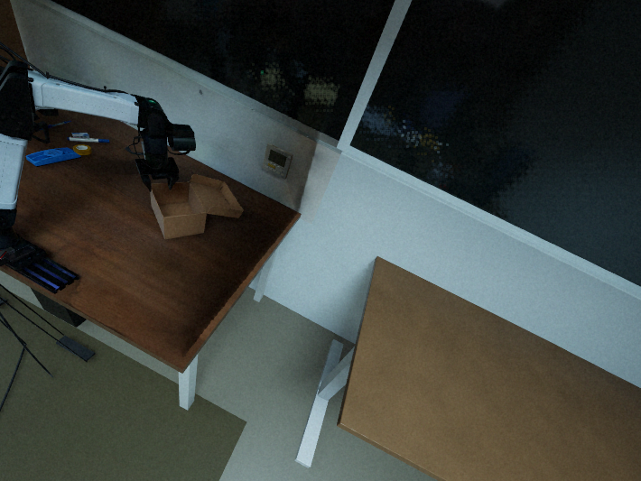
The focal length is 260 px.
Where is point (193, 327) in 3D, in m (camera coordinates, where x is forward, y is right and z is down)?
(0.721, -0.353, 0.239)

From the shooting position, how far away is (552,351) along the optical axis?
1.170 meters

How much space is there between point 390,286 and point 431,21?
3.031 ft

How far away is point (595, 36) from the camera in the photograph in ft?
2.223

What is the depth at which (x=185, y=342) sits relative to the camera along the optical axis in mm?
687

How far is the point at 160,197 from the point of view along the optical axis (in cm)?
96.8

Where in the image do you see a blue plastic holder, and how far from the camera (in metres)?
[55, 157], 0.957 metres

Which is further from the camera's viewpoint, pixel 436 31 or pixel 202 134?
pixel 202 134

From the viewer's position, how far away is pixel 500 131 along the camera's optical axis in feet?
2.813

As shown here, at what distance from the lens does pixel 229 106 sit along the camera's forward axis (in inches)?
42.28

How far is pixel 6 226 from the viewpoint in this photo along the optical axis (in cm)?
62.3

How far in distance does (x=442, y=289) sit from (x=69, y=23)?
205.4 centimetres

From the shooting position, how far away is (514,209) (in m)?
0.980

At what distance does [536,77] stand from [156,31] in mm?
1394

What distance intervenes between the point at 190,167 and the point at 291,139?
0.535 meters

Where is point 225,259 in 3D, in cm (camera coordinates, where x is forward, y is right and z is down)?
(91.8, -34.0, 6.5)

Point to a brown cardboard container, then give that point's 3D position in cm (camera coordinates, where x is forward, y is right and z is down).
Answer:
(175, 222), at (86.3, -48.8, -6.3)

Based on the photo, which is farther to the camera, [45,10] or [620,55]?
[45,10]

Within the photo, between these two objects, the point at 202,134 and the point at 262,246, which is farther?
the point at 202,134
